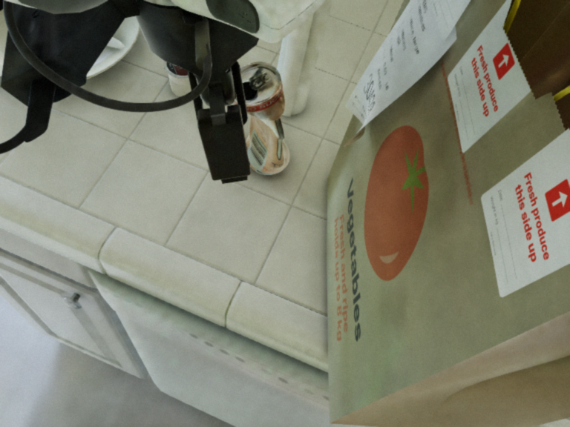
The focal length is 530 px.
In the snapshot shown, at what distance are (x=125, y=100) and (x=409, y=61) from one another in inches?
16.59

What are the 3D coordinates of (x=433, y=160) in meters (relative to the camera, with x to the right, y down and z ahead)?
(0.102, -0.036, 0.366)

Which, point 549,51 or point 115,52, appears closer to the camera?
point 549,51

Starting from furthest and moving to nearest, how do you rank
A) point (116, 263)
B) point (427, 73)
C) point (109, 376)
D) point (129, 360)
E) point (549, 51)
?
point (109, 376)
point (129, 360)
point (116, 263)
point (549, 51)
point (427, 73)

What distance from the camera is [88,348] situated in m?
1.232

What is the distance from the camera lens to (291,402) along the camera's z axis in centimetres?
79.8

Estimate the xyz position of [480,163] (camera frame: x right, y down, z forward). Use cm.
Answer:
(11.5, -2.9, 31.2)

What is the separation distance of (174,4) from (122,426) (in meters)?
1.313

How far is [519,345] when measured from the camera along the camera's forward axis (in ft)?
1.027

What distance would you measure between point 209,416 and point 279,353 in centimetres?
87.3

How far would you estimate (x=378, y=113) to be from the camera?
16.84 inches

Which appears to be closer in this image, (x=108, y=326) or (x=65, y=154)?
(x=65, y=154)

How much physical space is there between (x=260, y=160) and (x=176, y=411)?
38.73 inches

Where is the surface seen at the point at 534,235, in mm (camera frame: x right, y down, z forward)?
(121, 11, 258)

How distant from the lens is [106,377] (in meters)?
1.411

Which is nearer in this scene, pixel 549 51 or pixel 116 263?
pixel 549 51

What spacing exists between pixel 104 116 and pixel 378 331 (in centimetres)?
45.1

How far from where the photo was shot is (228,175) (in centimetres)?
36.7

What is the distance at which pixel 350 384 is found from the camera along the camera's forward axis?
18.72 inches

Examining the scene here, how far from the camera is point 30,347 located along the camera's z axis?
1428 millimetres

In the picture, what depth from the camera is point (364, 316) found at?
45.8cm

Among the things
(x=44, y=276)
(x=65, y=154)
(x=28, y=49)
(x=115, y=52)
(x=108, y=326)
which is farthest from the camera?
(x=108, y=326)

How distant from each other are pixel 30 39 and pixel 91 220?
361mm
